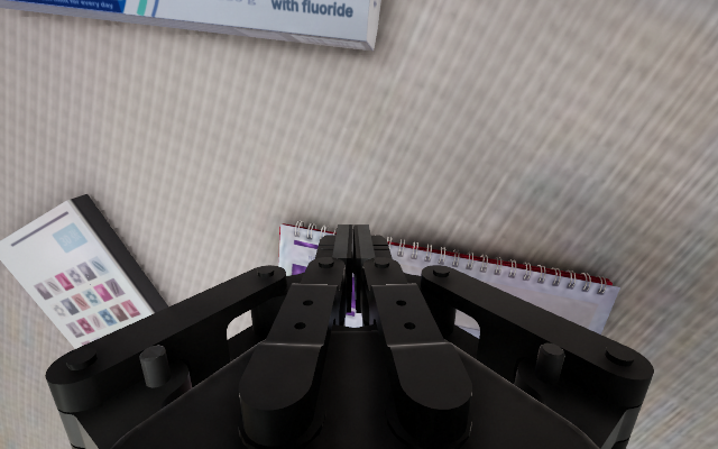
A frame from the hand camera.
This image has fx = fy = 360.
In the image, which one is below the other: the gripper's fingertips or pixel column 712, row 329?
pixel column 712, row 329

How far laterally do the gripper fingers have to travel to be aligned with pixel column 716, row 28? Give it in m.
right: 0.166 m

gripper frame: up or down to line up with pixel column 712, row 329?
down

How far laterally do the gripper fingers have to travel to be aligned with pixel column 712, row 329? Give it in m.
right: 0.215 m

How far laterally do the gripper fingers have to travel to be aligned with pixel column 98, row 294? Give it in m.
left: 0.192 m

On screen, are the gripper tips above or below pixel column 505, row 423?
above

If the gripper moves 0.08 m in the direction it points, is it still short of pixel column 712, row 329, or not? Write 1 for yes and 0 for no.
0

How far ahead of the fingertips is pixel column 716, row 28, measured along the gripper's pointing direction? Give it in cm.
3.9 cm

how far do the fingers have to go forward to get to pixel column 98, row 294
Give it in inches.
3.8 in

